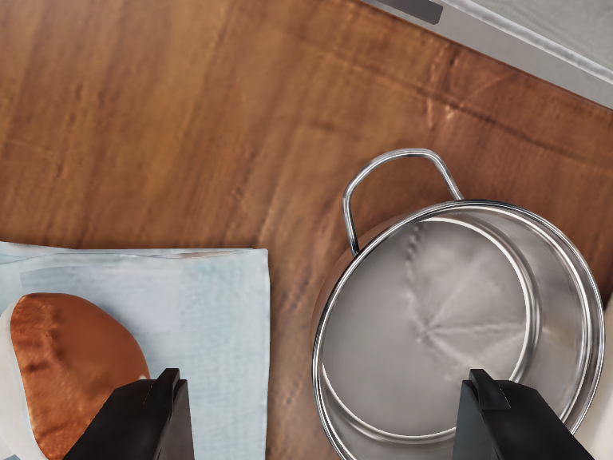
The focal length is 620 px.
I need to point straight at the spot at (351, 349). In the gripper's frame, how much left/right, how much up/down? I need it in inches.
It's 0.5 inches to the right and 1.7 inches down.

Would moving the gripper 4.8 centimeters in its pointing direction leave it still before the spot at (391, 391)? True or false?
true

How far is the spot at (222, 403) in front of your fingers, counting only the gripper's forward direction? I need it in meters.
The spot at (222, 403) is 0.071 meters ahead.

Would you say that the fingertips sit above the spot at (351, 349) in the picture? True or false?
False.

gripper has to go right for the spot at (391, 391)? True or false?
true

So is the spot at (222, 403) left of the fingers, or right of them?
For the spot at (222, 403), it's left.

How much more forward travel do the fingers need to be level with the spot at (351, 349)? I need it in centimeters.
Looks like 9.0 centimeters.

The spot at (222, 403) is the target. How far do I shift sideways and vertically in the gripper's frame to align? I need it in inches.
Aligning the claw with the spot at (222, 403) in the gripper's frame takes 1.2 inches to the left and 2.0 inches down.

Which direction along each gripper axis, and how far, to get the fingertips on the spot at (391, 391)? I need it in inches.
The fingertips will meet the spot at (391, 391) after a gripper-frame move of 1.1 inches to the right, 2.4 inches down and 3.5 inches forward.

